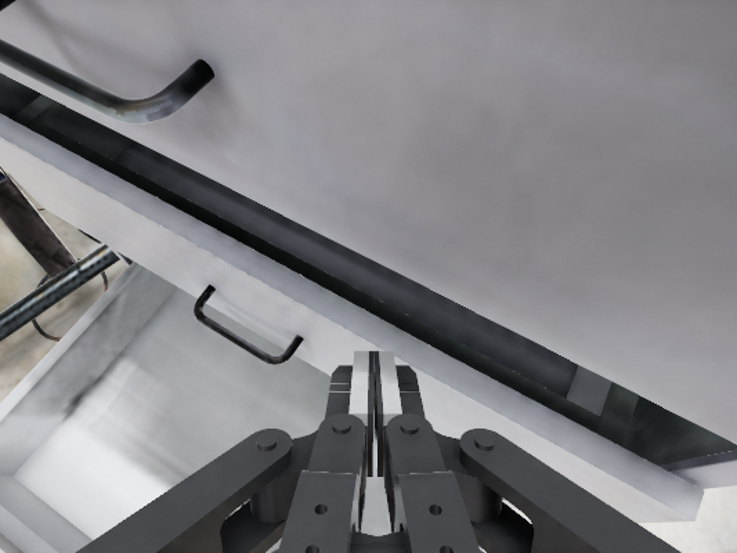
In this image, the depth of the spot at pixel (592, 321) is roughly 151 mm.
The range from the camera to the spot at pixel (723, 105) is 81 mm.
The distance between the camera and the spot at pixel (238, 255) comes out to 316 mm.
Of the spot at pixel (633, 291) and the spot at pixel (133, 470), the lower depth value goes to the spot at pixel (633, 291).
In camera coordinates, the spot at pixel (36, 314) has a depth of 758 mm.
Relative to the camera, the spot at pixel (614, 499) sits at a depth of 283 mm.
Going straight from the spot at pixel (36, 314) to the spot at pixel (633, 291) covers 878 mm.
